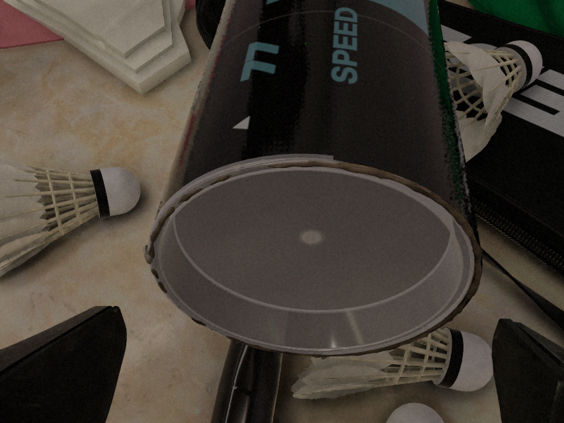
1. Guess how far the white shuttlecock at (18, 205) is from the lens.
approx. 0.306 metres
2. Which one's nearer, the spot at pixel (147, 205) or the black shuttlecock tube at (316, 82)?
the black shuttlecock tube at (316, 82)
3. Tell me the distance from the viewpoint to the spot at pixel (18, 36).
approx. 0.438 metres
